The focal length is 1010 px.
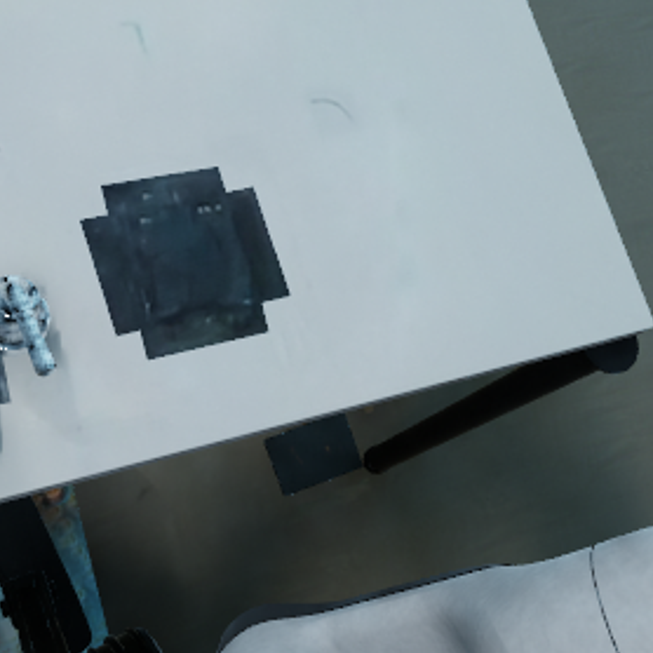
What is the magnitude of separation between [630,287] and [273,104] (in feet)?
1.204

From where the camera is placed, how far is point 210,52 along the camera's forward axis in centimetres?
87.1

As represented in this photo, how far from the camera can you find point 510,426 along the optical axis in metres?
1.617

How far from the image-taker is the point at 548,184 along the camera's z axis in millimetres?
935

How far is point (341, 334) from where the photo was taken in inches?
32.65

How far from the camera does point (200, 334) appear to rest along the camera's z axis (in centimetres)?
79.4

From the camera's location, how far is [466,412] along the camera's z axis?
1186 millimetres

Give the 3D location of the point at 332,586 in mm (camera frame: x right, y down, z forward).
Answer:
(8, 372, 1459)

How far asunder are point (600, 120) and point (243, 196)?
1200 millimetres

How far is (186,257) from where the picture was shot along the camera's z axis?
0.809 meters

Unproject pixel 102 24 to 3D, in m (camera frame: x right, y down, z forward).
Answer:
(-0.192, -0.258, 0.848)

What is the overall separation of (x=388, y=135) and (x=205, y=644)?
0.807 m

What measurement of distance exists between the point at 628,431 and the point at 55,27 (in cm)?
119.2

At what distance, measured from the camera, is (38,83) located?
2.677ft

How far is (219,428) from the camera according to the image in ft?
2.548

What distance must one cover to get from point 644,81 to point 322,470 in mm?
1011

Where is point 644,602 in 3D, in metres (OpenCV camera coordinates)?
(0.161, 0.139, 0.514)
